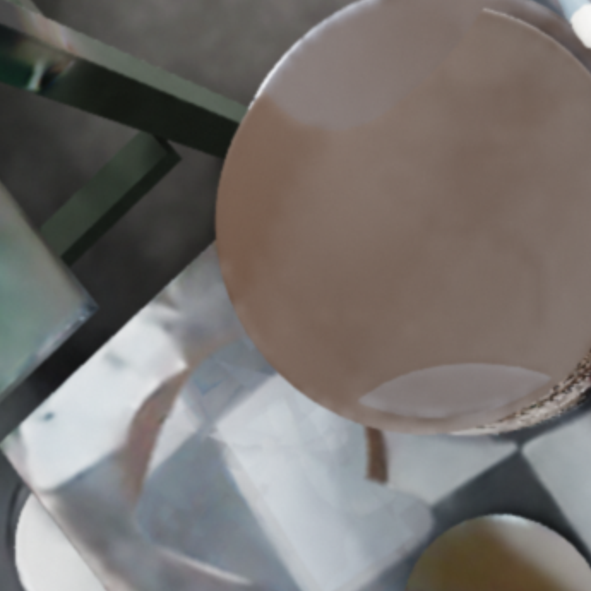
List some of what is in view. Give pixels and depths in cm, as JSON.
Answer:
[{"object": "brown round disc", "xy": [485, 189], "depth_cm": 83.3}]

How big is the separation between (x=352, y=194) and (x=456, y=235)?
0.063m

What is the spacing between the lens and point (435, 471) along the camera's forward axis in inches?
37.64

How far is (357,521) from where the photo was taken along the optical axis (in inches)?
38.16

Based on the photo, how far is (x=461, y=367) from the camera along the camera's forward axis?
83.1 centimetres

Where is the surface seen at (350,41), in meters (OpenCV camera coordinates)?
(0.030, -0.139, 0.862)

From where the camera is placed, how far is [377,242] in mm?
853

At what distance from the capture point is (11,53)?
130.9cm

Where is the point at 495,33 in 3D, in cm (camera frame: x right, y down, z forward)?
(10.7, -14.0, 83.6)

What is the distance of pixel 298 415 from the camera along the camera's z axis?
3.238ft

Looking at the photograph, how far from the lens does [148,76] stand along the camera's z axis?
154.4 centimetres

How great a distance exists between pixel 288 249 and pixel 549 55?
17.5 cm

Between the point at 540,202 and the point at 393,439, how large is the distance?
21.1cm

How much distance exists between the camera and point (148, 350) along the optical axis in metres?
1.023

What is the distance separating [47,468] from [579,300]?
0.400 meters
